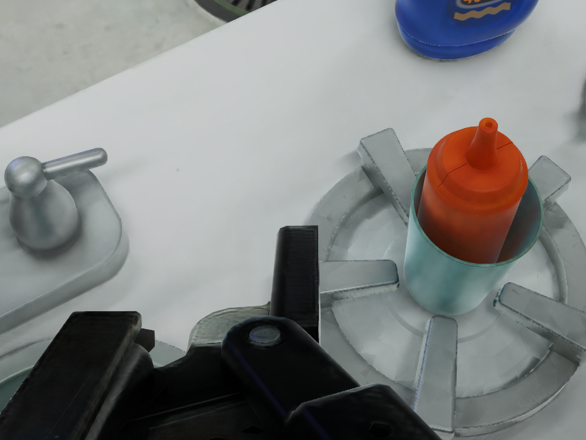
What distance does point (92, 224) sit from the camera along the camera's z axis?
0.392m

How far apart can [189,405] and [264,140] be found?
0.322 m

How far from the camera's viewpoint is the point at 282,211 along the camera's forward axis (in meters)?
0.414

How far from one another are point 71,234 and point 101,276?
0.023 meters

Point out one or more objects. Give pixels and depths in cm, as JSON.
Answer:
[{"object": "faucet handle", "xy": [36, 208], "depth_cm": 35.8}]

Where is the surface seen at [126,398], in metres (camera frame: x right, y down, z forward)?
(-0.020, 0.021, 0.106)

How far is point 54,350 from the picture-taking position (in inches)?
4.29

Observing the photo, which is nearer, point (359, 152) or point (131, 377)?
point (131, 377)

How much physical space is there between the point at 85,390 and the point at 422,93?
36.4 cm

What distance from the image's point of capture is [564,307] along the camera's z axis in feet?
1.209

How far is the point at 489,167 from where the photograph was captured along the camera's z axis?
0.300 m

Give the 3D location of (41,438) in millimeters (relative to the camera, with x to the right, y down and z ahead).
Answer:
(-26, 23, 93)

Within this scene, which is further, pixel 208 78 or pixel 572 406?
pixel 208 78

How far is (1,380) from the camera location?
373 mm

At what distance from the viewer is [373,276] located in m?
0.374

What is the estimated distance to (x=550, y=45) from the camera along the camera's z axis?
0.459m

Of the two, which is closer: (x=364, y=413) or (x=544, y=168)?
(x=364, y=413)

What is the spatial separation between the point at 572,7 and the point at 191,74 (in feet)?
0.674
